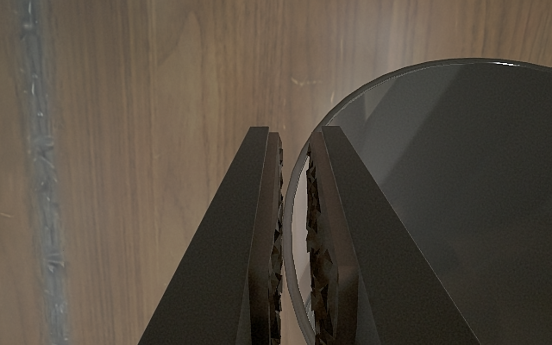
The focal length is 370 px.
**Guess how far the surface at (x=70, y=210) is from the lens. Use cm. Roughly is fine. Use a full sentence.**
The distance between the lens and the surface at (x=70, y=210) is 25 centimetres.

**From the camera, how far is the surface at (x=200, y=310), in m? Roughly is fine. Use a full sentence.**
Measured from the camera, the surface at (x=200, y=310) is 0.03 metres away.

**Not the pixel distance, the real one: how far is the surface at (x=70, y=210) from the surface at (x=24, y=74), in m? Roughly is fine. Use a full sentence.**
The distance from the surface at (x=70, y=210) to the surface at (x=24, y=74) is 0.09 metres.

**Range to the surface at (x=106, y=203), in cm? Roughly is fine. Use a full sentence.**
The surface at (x=106, y=203) sits 25 centimetres from the camera.

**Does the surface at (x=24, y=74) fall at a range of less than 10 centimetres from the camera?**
No.

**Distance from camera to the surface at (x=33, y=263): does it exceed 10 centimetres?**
Yes.

